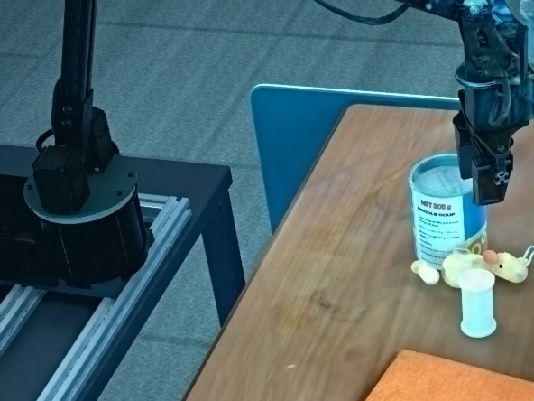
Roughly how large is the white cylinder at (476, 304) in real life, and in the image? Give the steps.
Actual span ≈ 5.6 cm
Edge pixels: (475, 269), (478, 337)
Span in pixels = sqrt((478 - 475)^2 + (337 - 269)^2) = 68 px
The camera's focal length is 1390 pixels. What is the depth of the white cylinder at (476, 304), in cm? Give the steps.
Depth = focal length * actual span / span in pixels = 1390 * 5.6 / 68 = 114.5 cm
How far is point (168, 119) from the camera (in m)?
2.804
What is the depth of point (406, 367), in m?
1.112
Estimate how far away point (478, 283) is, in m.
1.119
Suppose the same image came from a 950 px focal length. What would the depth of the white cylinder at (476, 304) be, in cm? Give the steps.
Depth = focal length * actual span / span in pixels = 950 * 5.6 / 68 = 78.2 cm
